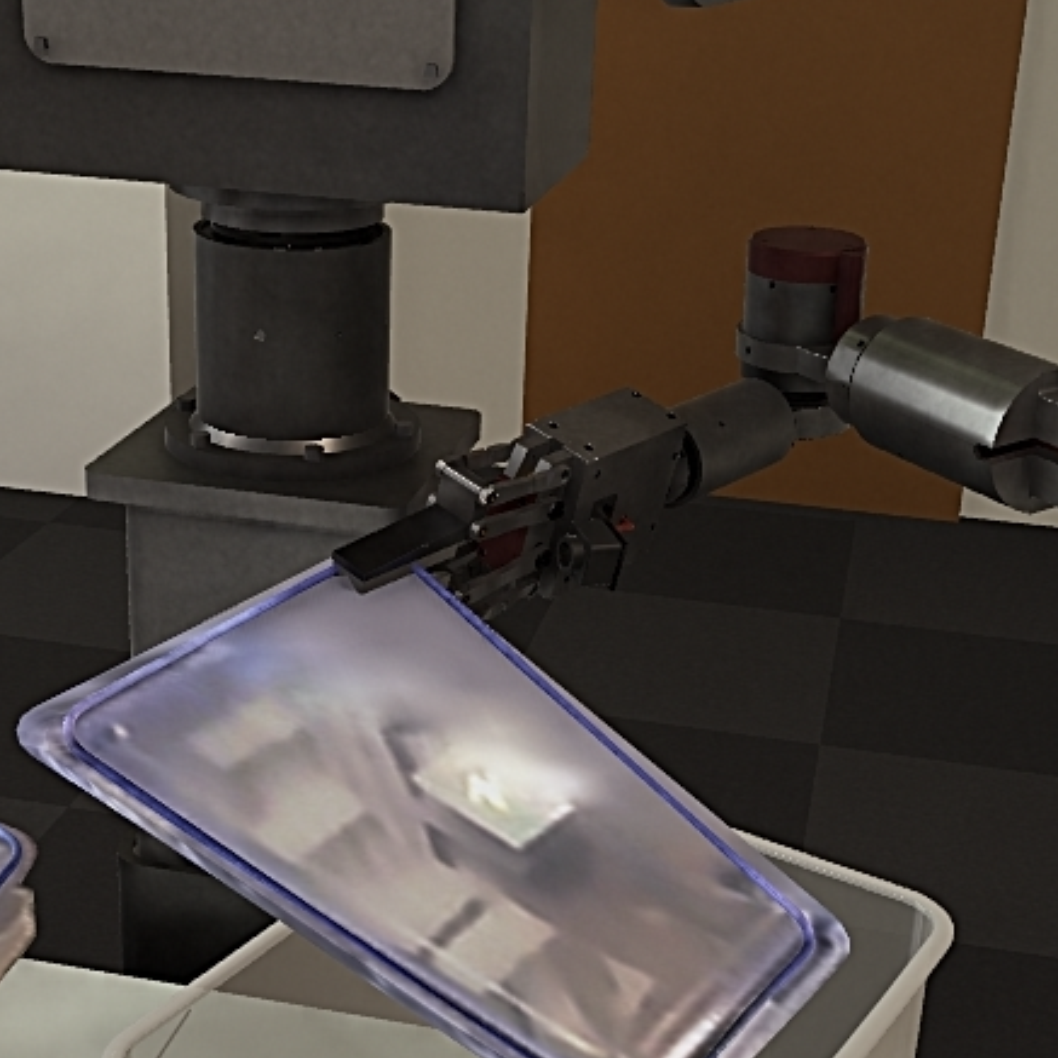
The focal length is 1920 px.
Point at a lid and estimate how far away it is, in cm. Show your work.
Location: (575, 901)
Edges: (183, 632), (776, 1033)
Size in the image = √((776 - 183)² + (1033 - 632)²) = 716 px
Actual size ≈ 28.0 cm
Distance from the camera = focal length × actual size / size in the image = 1920 × 28.0 / 716 = 75.1 cm
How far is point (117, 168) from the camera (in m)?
0.906
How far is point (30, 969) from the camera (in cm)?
101.0
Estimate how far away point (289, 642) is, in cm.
79.3
